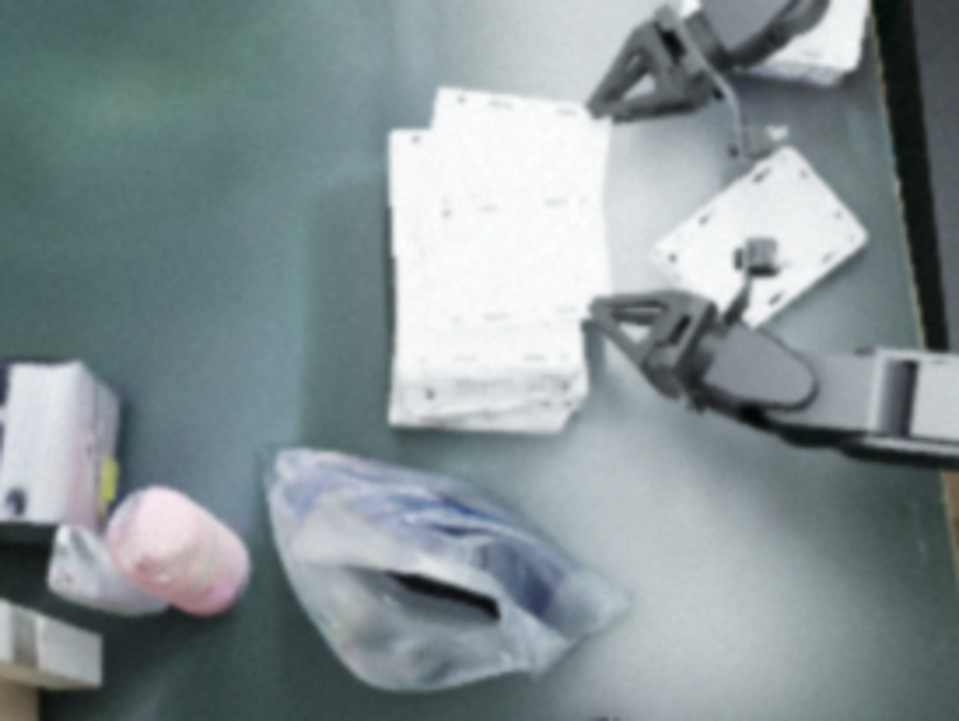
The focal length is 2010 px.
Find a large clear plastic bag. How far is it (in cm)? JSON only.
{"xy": [404, 554], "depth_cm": 143.4}
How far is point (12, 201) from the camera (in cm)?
172.1
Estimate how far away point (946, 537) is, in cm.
161.5
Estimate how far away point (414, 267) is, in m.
1.600
